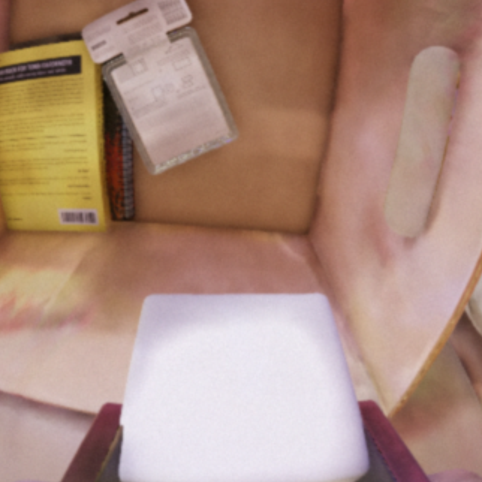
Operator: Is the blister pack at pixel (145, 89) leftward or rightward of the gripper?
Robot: left
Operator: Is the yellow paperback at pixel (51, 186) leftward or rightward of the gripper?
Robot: left
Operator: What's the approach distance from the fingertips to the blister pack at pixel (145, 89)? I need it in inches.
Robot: 8.7 inches
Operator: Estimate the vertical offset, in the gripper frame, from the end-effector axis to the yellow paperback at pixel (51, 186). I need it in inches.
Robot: up: 3.2 inches
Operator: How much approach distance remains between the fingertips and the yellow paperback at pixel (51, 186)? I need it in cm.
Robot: 25.8 centimeters
